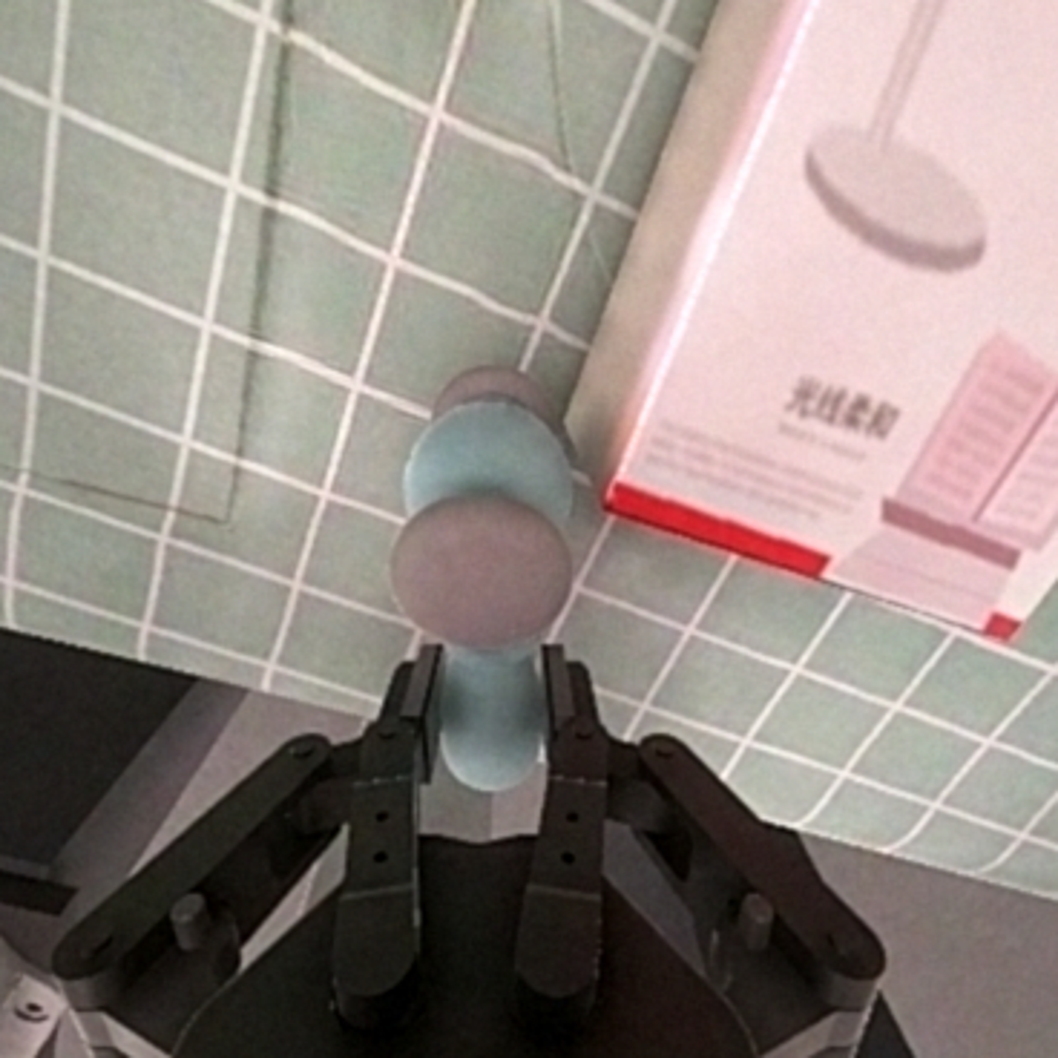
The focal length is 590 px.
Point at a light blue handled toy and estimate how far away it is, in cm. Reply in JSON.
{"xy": [495, 507], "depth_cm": 9.7}
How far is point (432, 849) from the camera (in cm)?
11.3
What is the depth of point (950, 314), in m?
0.105
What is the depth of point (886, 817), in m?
0.265
